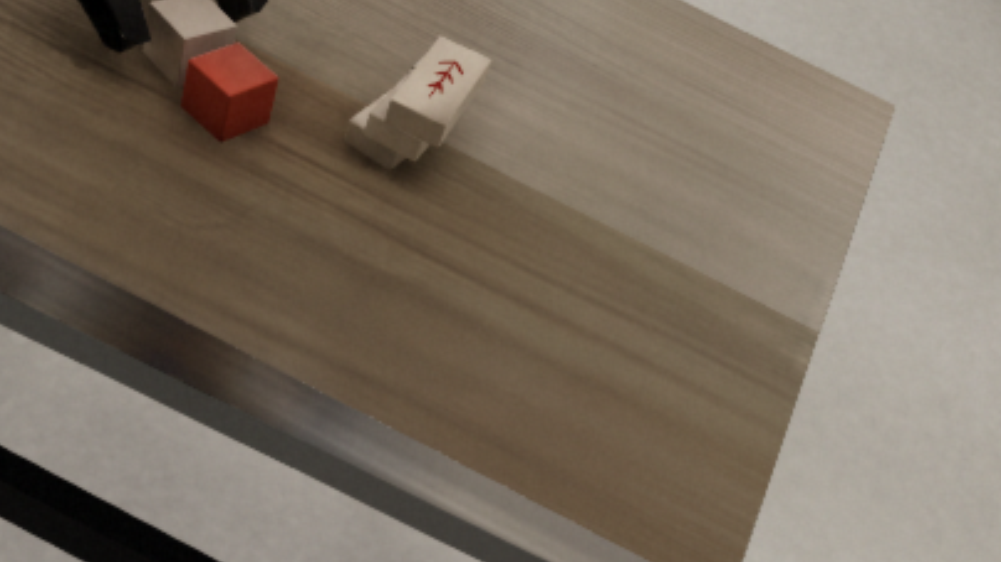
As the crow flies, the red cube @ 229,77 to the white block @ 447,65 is 100 millimeters.
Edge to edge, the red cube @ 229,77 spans 44 millimeters.
